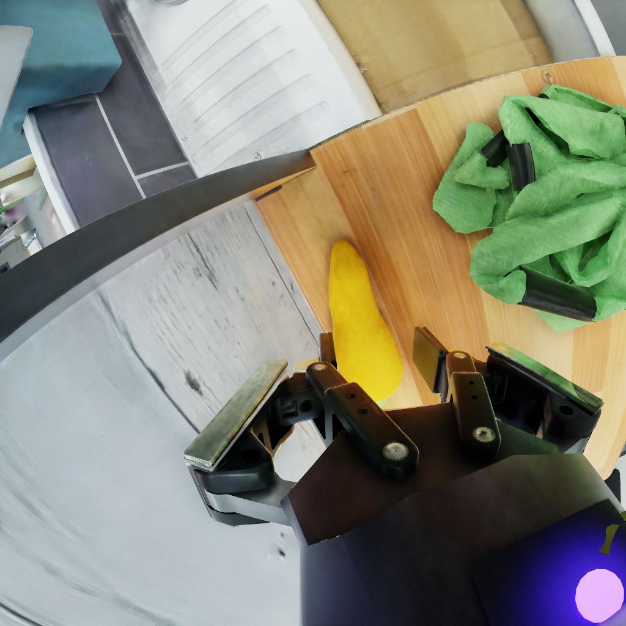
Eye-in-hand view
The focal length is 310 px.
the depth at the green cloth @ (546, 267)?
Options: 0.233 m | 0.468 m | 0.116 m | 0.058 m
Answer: 0.116 m
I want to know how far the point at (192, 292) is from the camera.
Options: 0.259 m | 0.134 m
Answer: 0.134 m
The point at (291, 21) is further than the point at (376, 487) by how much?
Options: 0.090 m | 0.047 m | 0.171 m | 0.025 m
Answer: 0.047 m
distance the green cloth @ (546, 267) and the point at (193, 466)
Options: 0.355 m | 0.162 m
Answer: 0.162 m
